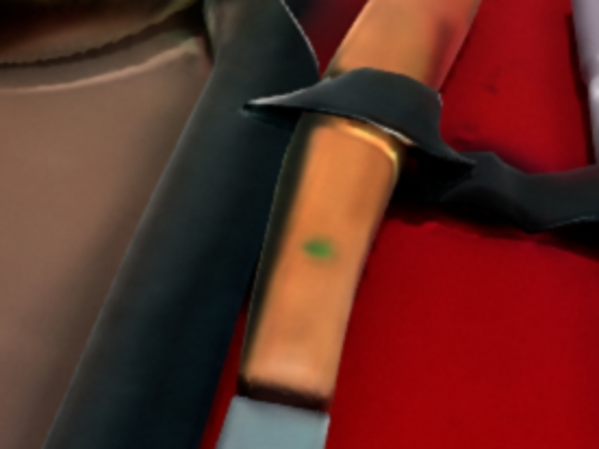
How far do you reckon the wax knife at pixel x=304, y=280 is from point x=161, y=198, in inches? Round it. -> approx 1 in
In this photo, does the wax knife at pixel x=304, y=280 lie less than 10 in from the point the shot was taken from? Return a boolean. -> true
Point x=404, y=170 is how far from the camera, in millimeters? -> Roughly 198 mm.
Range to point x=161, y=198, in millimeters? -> Depth: 182 mm.
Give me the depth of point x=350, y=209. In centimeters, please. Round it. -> I'd estimate 17 cm.
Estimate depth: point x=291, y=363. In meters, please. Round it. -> Close to 0.15 m.
